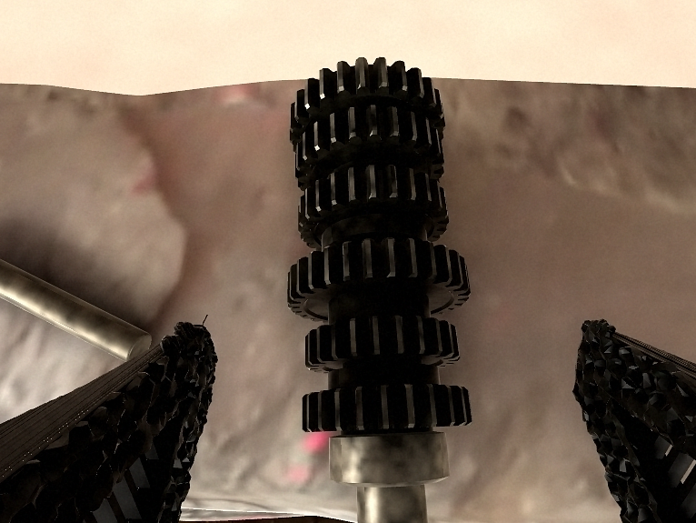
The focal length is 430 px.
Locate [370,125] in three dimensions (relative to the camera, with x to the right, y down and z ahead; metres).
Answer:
(0.006, -0.038, 0.119)

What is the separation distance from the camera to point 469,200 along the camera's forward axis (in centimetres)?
16.6

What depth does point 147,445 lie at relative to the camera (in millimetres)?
72

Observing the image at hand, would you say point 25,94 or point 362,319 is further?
point 25,94

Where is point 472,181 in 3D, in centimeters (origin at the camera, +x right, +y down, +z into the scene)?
(4.9, -3.2, 16.9)

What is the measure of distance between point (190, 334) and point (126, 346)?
0.056 m

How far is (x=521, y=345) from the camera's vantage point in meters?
0.146

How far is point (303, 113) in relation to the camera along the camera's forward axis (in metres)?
0.132

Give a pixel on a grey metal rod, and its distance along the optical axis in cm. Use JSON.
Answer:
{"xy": [84, 316], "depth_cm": 13.7}

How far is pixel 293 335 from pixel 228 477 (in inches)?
1.89

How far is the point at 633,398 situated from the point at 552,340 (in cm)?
6.5

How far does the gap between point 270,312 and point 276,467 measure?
0.049 meters

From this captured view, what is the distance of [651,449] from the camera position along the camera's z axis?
84 millimetres

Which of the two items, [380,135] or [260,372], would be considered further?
[260,372]

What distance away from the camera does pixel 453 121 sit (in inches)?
7.07

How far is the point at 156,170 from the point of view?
0.170 m

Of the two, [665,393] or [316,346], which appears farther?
[316,346]

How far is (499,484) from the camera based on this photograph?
132mm
